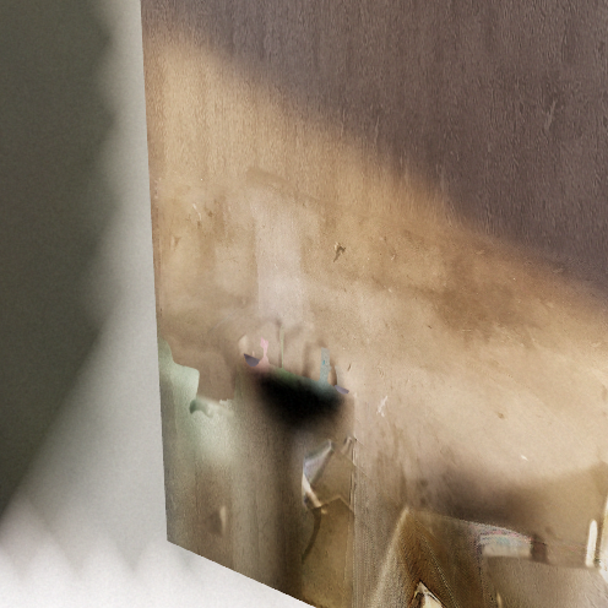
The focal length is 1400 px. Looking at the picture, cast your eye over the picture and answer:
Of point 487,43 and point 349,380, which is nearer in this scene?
point 487,43

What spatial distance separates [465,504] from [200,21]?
1643 mm

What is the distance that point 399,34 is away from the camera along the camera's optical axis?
3774 mm

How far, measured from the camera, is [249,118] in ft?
13.774

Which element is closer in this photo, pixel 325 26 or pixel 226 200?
pixel 325 26

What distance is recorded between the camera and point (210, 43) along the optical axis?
4203 millimetres

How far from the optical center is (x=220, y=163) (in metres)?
4.331

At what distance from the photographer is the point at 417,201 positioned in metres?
3.908

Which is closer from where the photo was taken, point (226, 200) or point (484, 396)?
point (484, 396)

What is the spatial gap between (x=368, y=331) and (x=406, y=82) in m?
0.778

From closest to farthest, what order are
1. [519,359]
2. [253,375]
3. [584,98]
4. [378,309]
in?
[584,98] → [519,359] → [378,309] → [253,375]

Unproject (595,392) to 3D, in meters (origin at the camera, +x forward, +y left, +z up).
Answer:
(3.741, -0.773, -0.236)

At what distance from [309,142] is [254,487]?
125.5 centimetres

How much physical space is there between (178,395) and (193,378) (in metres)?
0.112

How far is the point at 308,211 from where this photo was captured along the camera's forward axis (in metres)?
4.167

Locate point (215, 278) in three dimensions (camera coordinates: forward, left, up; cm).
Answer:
(450.1, 28.6, 8.1)

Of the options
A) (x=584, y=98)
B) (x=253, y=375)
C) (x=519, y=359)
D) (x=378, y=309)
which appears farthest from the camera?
(x=253, y=375)

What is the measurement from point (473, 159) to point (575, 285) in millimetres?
428

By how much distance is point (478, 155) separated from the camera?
3.735 m

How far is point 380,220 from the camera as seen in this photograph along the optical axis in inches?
157.80

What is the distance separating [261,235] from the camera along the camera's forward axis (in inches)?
169.91

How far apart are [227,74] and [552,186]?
3.651ft

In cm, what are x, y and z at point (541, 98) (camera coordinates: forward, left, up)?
(356.7, -60.3, 52.2)
